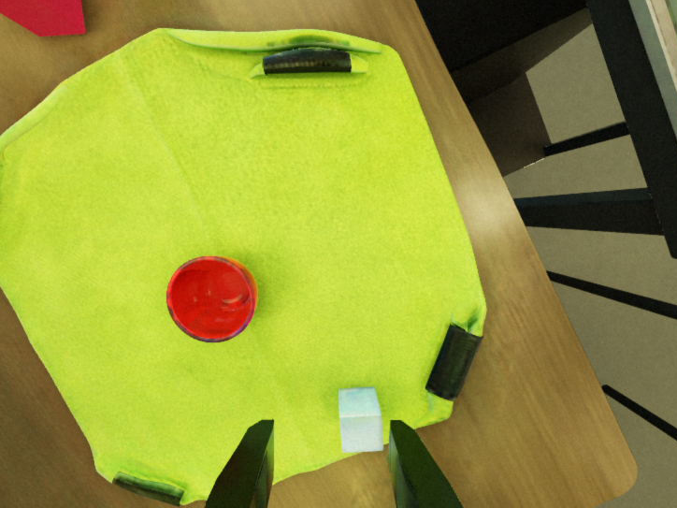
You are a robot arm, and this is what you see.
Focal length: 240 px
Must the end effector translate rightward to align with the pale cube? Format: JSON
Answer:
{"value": true}
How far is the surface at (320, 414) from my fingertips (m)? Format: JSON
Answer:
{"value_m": 0.054}
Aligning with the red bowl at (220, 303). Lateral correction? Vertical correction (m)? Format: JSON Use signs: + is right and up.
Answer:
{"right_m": -0.070, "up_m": 0.055}
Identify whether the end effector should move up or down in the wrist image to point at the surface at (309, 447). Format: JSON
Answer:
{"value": "down"}
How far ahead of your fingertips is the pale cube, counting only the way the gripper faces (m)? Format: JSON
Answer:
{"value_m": 0.023}
